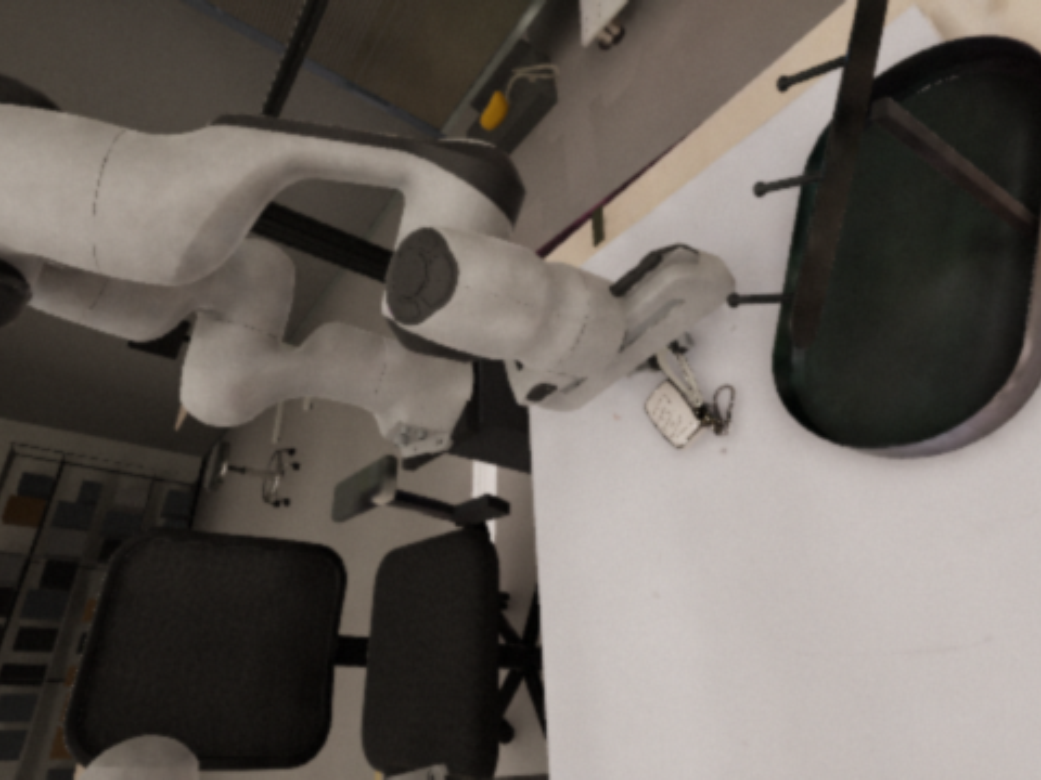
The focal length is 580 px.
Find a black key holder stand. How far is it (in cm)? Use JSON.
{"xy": [944, 354], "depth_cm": 38.7}
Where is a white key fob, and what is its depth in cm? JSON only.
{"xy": [669, 410], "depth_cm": 55.2}
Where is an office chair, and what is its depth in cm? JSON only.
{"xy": [243, 605], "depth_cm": 134.2}
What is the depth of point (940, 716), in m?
0.34
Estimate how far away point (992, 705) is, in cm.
32.6
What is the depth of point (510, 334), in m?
0.41
